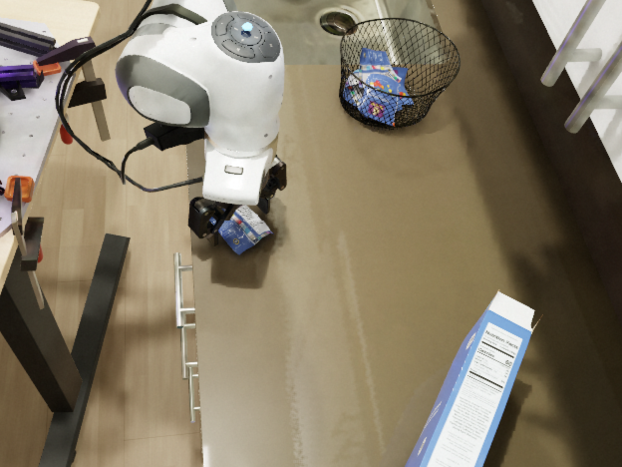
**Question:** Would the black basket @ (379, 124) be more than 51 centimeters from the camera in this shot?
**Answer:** yes

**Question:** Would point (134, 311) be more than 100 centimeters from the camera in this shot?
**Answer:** yes

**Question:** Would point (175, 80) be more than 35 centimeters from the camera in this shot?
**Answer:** yes

